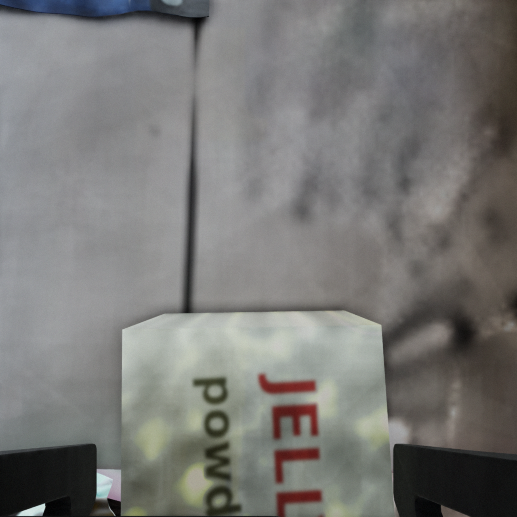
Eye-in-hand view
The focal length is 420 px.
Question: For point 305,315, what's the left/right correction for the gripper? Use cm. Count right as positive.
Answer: 1.7

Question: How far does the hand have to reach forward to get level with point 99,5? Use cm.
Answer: 2.6

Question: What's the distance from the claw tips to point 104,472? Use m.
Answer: 0.058

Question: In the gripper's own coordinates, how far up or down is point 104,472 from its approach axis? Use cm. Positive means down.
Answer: 1.6

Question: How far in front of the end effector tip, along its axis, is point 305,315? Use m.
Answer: 0.013

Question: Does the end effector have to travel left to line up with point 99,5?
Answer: yep

